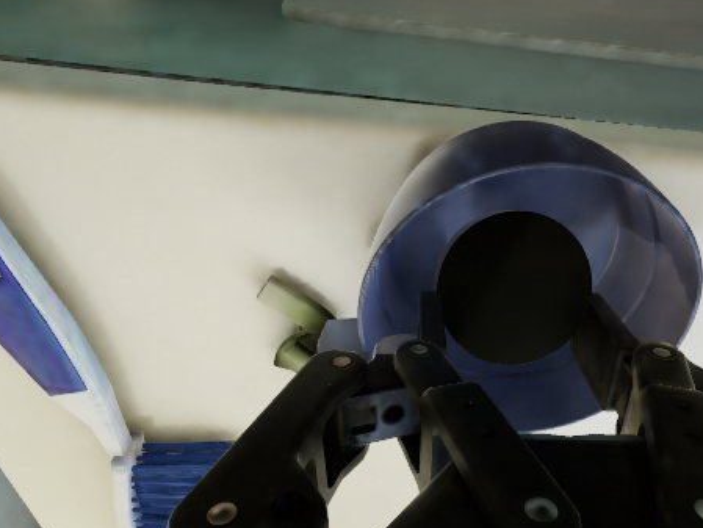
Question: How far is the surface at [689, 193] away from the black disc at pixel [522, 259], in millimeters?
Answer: 79

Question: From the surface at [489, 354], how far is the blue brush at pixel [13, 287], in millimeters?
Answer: 181

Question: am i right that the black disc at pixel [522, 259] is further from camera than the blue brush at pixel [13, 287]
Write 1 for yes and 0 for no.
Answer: 0

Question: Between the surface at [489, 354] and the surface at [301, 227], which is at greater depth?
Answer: surface at [301, 227]

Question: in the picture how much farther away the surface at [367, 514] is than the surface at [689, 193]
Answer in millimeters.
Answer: 135

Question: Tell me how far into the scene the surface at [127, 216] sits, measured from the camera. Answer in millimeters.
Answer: 214

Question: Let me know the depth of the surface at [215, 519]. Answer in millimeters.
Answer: 77

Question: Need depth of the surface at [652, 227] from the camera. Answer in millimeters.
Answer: 162

